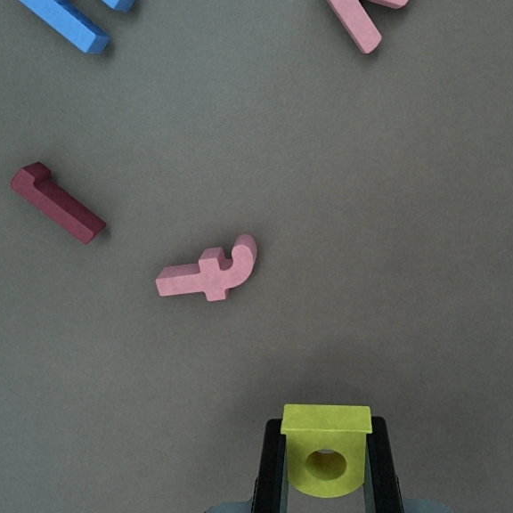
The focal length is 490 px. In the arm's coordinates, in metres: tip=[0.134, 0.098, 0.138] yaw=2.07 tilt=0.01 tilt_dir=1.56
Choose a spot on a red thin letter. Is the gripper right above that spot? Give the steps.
Red thin letter: pixel (77, 223)
Where the gripper would land: (323, 349)
Error right in the image ≈ -0.081 m
Error up in the image ≈ 0.057 m
Image right, in the arm's axes = (cos(yaw), sin(yaw)) = (cos(2.07), sin(2.07)) = (-0.479, 0.878)
Image up, in the arm's axes = (-sin(yaw), cos(yaw)) = (-0.878, -0.479)
Move = error right * image right + error up * image up = -0.081 * (-0.479, 0.878) + 0.057 * (-0.878, -0.479) = (-0.011, -0.098) m
New position = tip + move = (0.134, 0.098) + (-0.011, -0.098) = (0.123, 0.000) m
Distance to move = sqrt((-0.011)^2 + (-0.098)^2) = 0.099 m
Lined up (within 0.02 m)? 0.099 >= 0.02, so no
